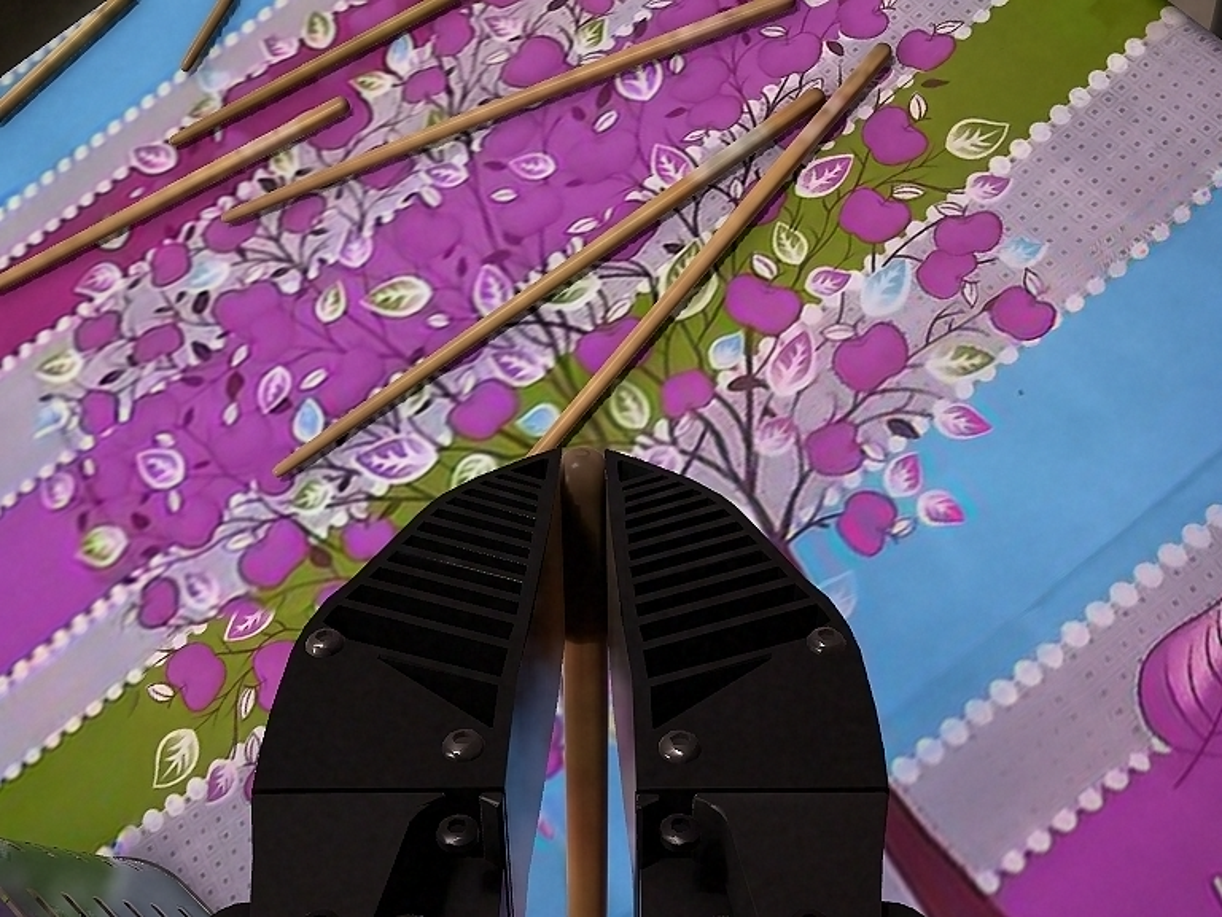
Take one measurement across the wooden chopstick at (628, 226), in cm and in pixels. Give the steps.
True size ≈ 23.2 cm
Opposite edges: (273, 472), (824, 92)
Apparent size = √((824 − 273)² + (472 − 92)²) = 669 px
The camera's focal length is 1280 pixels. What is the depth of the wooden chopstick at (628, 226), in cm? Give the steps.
Depth = focal length × true size ÷ apparent size = 1280 × 23.2 ÷ 669 = 44.4 cm
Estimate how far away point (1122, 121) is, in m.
0.415
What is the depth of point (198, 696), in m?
0.428
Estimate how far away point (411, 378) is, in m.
0.445
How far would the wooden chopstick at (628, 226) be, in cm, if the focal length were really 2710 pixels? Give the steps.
Depth = focal length × true size ÷ apparent size = 2710 × 23.2 ÷ 669 = 94.0 cm
